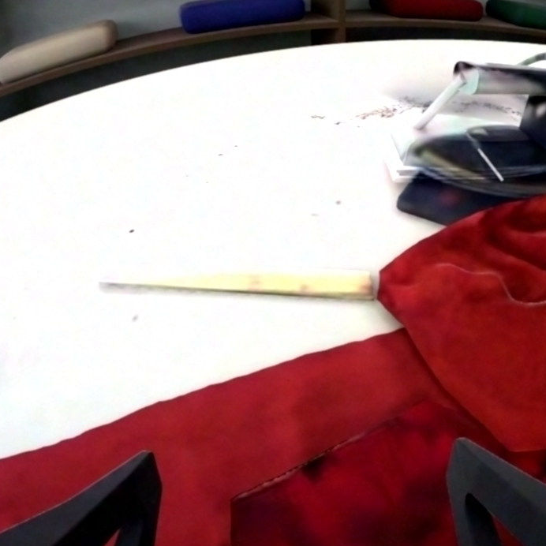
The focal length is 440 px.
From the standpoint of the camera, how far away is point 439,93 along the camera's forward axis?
78.5 cm

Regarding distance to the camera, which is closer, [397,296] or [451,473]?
[451,473]

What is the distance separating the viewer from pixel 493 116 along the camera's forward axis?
69.9 cm

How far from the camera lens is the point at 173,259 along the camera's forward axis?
0.443 meters

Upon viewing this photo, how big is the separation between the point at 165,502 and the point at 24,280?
314mm

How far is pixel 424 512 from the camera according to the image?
235 millimetres

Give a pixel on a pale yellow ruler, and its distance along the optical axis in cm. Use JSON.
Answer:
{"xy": [252, 278], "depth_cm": 40.5}

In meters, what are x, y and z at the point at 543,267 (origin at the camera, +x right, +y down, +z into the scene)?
(0.256, -0.010, 0.366)

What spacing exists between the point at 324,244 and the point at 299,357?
0.144m

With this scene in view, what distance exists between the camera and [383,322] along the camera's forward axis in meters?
0.359

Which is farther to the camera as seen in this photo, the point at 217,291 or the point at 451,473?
the point at 217,291

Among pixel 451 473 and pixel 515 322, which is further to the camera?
pixel 515 322

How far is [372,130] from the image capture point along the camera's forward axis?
2.122 feet

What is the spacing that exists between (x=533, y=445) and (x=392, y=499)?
11.0cm

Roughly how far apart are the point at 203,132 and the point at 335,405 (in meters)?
0.518

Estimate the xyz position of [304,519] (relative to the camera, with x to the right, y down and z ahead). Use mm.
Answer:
(17, 150, 241)

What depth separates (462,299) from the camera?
34.2 cm

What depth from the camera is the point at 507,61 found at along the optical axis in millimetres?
1038
